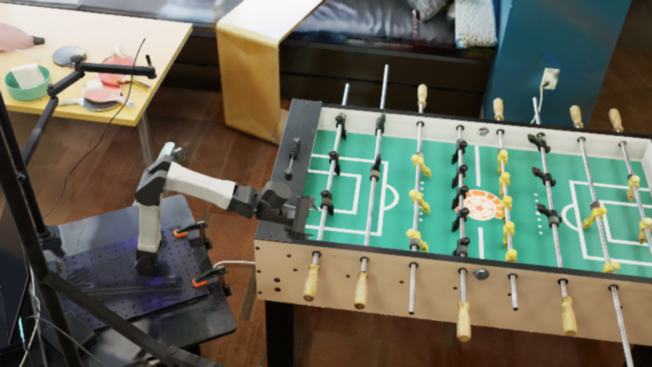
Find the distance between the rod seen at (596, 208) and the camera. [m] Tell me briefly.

Approximately 2.4 meters.

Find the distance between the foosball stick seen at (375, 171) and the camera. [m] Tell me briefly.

Approximately 2.5 meters.

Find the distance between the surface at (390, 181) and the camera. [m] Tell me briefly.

Approximately 2.6 meters.

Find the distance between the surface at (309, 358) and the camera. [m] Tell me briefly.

Approximately 2.9 meters.

